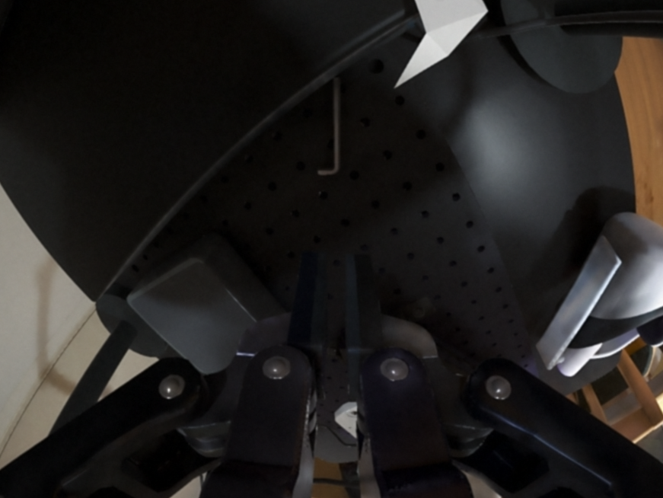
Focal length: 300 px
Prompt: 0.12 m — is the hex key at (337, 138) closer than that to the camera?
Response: No.

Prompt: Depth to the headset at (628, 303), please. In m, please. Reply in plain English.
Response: It's 0.15 m away.

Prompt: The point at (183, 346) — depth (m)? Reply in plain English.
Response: It's roughly 0.26 m from the lens.

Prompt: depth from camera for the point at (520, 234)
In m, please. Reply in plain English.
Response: The point at (520, 234) sits about 0.22 m away.

